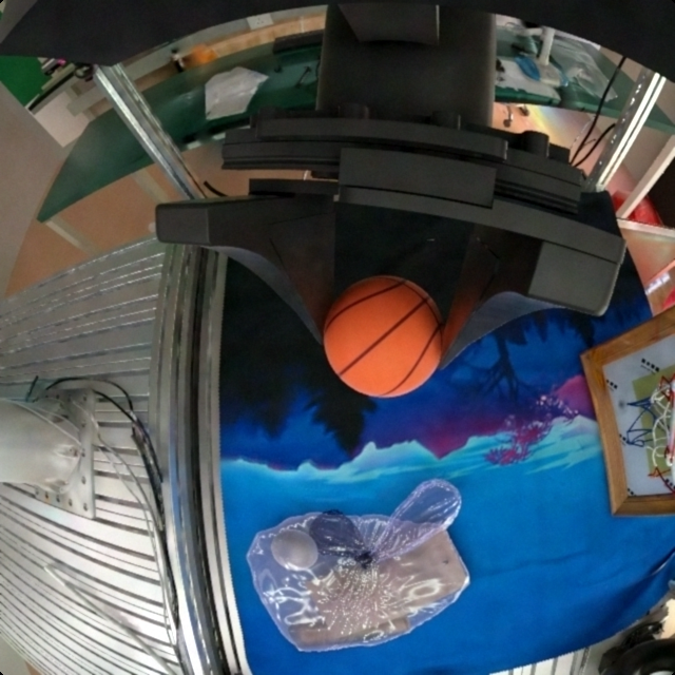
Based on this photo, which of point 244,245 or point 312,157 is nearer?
point 312,157

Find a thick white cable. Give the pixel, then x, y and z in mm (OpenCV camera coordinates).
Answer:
[98,610], at (-397, 453, 301)

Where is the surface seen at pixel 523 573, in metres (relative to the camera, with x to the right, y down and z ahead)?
(0.262, 0.332, 0.323)

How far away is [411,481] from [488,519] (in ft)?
0.407

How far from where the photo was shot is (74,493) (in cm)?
38.0

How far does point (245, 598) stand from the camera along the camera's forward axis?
0.371 meters

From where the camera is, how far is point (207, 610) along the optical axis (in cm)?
35.3

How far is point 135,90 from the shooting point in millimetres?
278

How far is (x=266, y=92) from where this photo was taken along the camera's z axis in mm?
719

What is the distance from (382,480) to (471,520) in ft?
0.452

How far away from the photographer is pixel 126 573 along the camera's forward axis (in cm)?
34.4

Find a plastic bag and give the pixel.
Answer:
[317,584]

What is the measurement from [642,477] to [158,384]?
0.705 m

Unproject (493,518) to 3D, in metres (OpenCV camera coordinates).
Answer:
(0.210, 0.244, 0.360)

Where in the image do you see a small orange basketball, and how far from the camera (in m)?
(382, 329), 0.139 m

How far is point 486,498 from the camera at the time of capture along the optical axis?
371 millimetres

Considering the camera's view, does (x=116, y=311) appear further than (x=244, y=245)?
Yes

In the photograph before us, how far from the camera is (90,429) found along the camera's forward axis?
408 mm

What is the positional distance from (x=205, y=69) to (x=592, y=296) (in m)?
1.427

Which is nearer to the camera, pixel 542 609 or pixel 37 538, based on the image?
pixel 542 609
